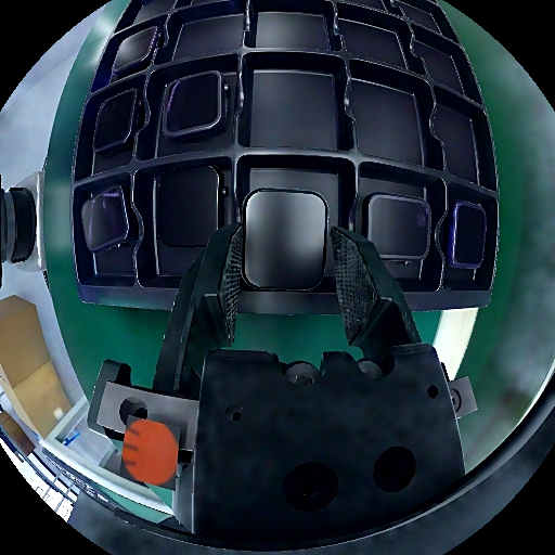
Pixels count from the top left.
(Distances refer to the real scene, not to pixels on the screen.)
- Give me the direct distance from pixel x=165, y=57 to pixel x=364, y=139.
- 152 millimeters
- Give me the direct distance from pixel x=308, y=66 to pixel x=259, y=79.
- 32 millimeters
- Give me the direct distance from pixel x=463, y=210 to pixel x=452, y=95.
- 87 millimeters
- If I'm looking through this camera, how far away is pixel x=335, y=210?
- 121 millimeters
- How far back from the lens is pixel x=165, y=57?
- 87 millimeters
